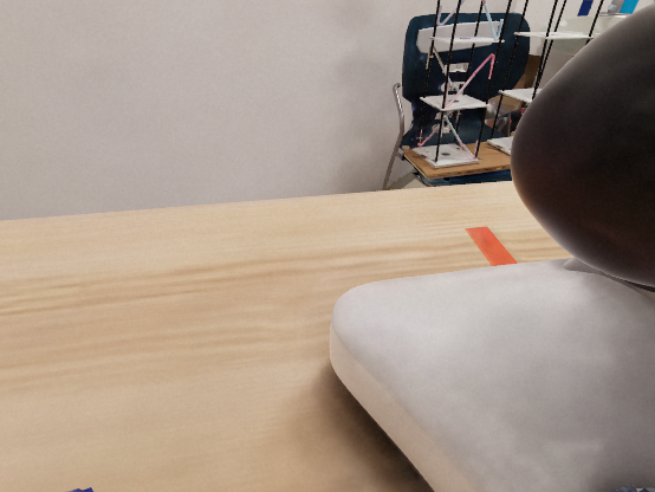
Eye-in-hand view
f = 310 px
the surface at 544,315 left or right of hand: right
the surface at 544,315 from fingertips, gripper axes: right by 2.6 in, up by 1.1 in, forward by 1.4 in
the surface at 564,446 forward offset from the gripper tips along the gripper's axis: 0.4 in
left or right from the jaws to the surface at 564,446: right
